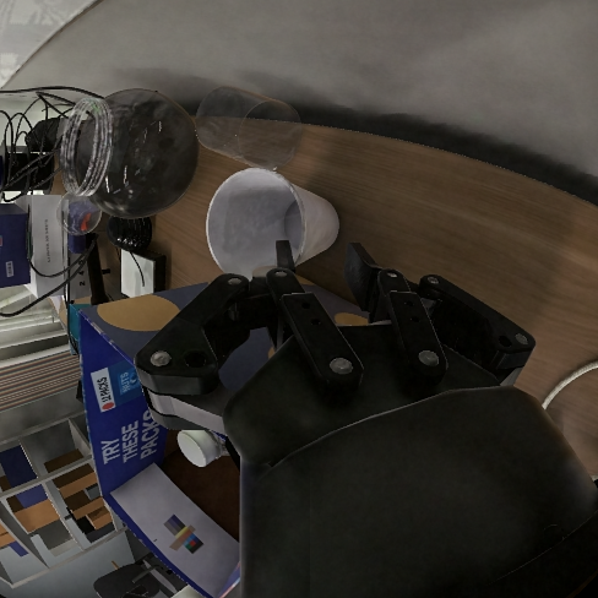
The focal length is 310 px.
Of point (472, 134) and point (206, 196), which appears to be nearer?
point (472, 134)

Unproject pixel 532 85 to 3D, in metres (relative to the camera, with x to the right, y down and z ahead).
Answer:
(0.138, -0.113, 0.113)

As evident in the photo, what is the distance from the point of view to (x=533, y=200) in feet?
0.69

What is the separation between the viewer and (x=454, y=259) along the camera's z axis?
0.26 meters

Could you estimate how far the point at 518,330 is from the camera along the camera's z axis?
0.10m

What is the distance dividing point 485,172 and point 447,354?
0.715 feet

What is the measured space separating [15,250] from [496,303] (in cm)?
76.2

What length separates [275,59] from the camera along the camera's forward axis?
19.9 centimetres

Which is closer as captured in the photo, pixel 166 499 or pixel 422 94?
pixel 422 94

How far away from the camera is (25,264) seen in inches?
17.98

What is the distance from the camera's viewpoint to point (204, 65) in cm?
23.5

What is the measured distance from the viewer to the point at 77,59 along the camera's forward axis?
20.4 cm

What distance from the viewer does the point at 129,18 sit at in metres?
0.13

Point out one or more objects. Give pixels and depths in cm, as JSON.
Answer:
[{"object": "thin white rope", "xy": [555, 390], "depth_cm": 22.4}, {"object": "clear round container", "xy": [151, 139], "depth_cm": 27.5}, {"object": "small dark blue carton", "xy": [1, 268], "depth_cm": 41.3}]

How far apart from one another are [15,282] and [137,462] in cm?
48.9

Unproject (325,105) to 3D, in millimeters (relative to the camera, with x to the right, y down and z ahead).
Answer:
(37, -230, 326)

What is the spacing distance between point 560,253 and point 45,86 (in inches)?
29.44
